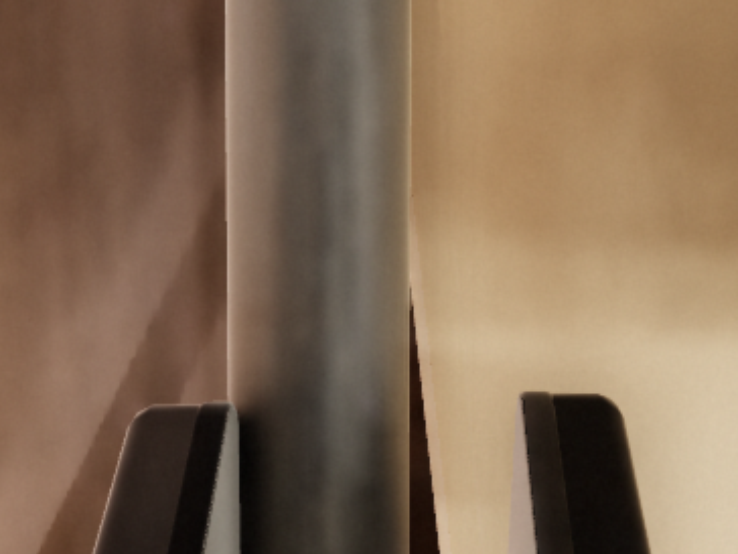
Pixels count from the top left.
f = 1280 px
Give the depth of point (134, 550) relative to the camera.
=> About 69 mm.
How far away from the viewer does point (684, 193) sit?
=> About 102 mm.
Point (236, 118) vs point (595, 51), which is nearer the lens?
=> Point (236, 118).
